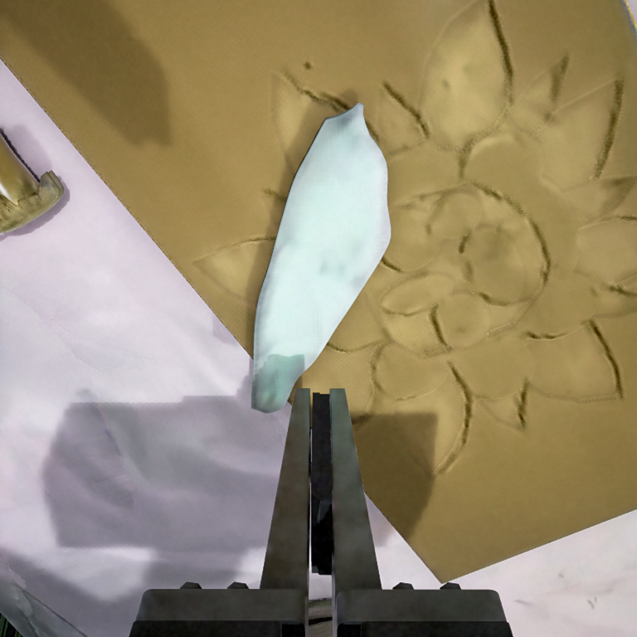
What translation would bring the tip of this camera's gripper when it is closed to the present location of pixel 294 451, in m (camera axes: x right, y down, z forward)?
(-0.006, 0.001, -0.028)

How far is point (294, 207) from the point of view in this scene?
224 mm

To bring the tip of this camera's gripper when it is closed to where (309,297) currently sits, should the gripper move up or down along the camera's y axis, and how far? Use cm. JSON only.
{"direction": "up", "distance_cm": 3.8}

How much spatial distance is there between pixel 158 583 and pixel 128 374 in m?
0.135

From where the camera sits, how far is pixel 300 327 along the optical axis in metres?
0.247

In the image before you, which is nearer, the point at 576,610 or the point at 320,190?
the point at 320,190

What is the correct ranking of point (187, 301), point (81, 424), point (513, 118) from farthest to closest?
point (81, 424), point (187, 301), point (513, 118)

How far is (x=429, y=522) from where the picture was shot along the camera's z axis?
0.300 meters

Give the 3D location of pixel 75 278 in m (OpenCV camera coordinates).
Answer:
(-0.100, -0.017, 0.265)

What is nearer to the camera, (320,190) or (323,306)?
(320,190)

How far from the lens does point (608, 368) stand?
263mm

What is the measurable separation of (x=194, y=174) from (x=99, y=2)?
2.33 inches

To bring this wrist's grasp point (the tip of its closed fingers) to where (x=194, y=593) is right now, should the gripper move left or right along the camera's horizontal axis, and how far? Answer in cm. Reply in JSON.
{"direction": "left", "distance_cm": 2.1}

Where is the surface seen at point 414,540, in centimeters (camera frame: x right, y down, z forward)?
(4.6, 10.6, 30.6)

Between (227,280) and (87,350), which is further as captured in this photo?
(87,350)

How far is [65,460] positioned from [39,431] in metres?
0.020

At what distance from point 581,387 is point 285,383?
12.3cm

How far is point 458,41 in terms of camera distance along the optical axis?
8.10 inches

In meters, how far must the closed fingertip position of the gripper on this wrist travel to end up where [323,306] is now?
0.075

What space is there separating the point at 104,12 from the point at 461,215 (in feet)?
0.445

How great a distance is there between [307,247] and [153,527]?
0.185m

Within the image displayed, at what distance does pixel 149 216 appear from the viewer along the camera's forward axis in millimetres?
231

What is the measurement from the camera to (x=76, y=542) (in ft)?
1.098

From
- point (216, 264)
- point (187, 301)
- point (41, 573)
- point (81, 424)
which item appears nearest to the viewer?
point (216, 264)

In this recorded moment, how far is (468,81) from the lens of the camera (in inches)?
8.32

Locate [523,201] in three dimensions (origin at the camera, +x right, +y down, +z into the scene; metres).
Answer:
(0.073, -0.042, 0.229)

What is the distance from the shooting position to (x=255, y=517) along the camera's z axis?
32.6 centimetres
